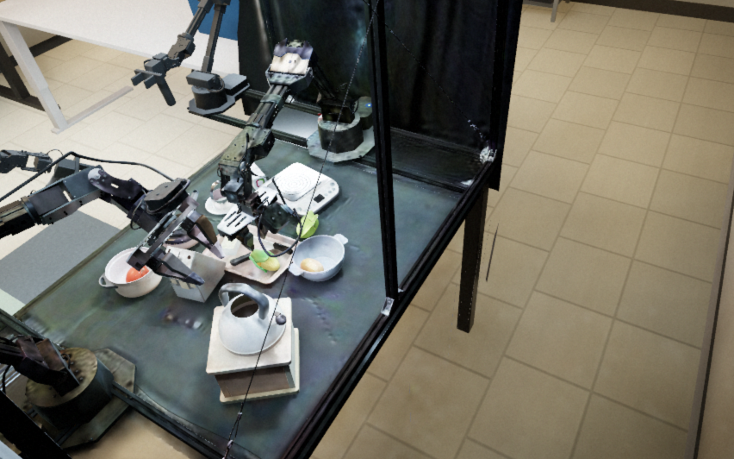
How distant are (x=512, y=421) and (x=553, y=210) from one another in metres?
1.08

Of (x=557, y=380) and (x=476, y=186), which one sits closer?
(x=476, y=186)

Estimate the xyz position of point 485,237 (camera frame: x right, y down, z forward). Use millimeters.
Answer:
(528, 36, 2344)

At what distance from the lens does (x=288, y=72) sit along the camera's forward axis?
1.19 m

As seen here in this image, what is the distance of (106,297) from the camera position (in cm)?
122.5

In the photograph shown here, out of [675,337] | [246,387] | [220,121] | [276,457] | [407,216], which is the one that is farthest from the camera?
[675,337]

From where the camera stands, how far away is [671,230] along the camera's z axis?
229.3 centimetres

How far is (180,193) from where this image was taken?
770mm

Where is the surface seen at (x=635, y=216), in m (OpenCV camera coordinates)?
(1.215, -0.057, 2.371)

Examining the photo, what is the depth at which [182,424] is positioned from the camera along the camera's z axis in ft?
3.23

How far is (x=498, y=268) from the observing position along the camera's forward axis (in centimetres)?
220.6

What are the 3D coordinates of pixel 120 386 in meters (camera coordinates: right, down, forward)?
(-0.478, 0.303, 1.029)

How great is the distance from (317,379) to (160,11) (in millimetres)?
2290

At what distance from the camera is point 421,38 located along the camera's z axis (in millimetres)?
1403

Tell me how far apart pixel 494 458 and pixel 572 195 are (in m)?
1.36

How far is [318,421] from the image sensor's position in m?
0.95

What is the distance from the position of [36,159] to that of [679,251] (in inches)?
92.23

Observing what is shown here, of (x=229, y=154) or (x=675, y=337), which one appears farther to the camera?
(x=675, y=337)

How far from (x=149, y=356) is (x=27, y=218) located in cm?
42.4

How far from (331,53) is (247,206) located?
71.5 centimetres

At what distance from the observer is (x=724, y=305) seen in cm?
180.5

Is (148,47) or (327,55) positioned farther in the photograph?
(148,47)

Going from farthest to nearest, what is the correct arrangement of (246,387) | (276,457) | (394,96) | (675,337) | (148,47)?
(148,47)
(675,337)
(394,96)
(246,387)
(276,457)
